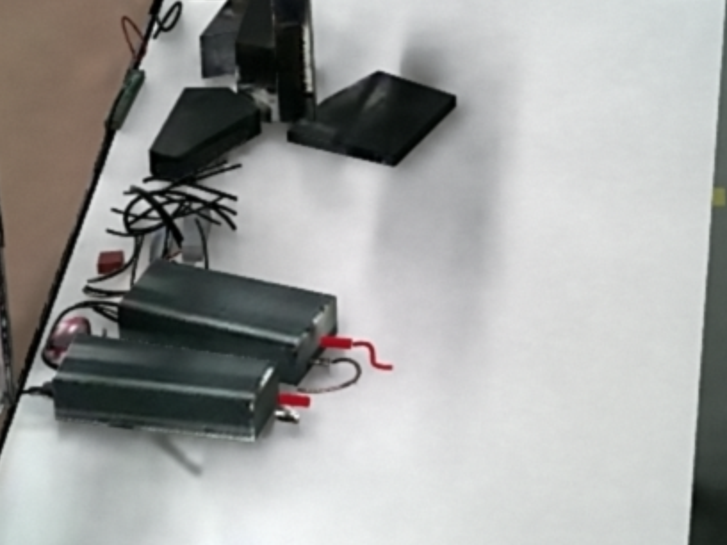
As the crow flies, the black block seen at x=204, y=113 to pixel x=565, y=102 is 0.5 m.
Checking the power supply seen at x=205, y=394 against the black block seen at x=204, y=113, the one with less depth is the power supply.
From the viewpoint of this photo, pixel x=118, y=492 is 3.8 m away.
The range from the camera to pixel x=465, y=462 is 3.9 m.
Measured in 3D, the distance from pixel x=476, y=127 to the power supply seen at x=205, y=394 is 0.8 m.
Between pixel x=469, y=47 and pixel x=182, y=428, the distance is 1.0 m.
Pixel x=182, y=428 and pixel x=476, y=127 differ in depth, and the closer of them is pixel x=182, y=428.
